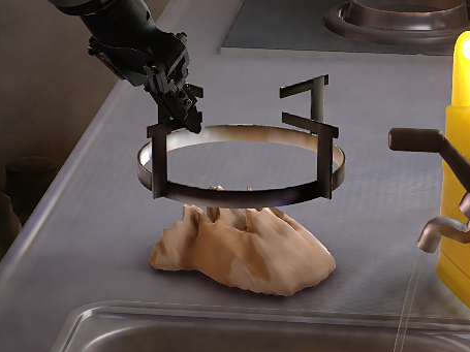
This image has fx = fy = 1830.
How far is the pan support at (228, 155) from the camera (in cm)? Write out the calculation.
True size ≈ 18.3 cm
Opposite edges: (137, 173), (338, 134)
Size in pixels = √((338 − 137)² + (173 − 134)²) = 205 px
Distance from the camera = focal length × true size / size in pixels = 1830 × 18.3 / 205 = 163.4 cm
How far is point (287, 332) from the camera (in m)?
1.57
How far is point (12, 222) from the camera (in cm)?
339.9
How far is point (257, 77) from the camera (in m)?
2.27
